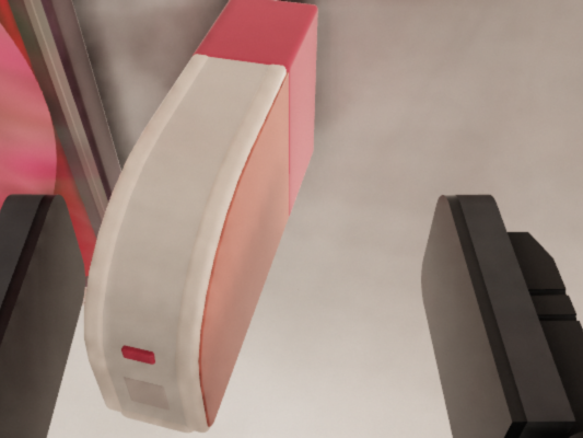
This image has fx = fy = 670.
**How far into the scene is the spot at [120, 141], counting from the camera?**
5.6 inches

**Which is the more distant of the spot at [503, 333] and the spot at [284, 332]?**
The spot at [284, 332]

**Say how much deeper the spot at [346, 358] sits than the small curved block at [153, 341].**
4.8 inches

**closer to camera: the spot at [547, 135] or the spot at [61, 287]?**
The spot at [61, 287]

